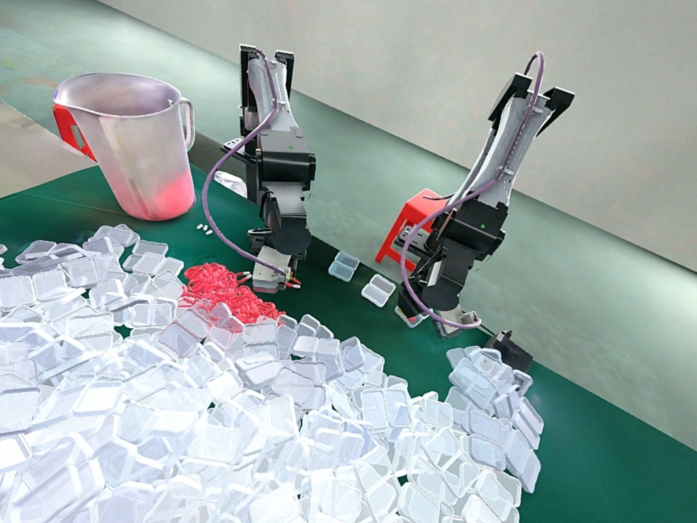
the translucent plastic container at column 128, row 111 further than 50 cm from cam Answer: yes
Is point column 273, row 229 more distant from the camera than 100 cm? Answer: no
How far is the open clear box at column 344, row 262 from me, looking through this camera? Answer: About 74 cm.
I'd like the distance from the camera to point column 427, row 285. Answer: 45 cm from the camera.
